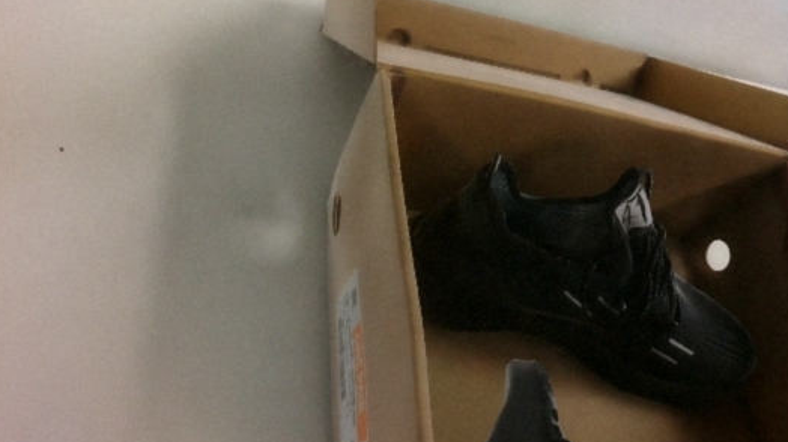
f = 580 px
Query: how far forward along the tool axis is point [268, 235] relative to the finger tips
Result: 24.1cm.
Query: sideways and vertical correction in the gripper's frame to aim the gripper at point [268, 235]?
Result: Left by 15.9cm and down by 3.9cm.
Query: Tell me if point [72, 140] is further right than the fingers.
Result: No.
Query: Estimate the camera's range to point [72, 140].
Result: 34.6cm.
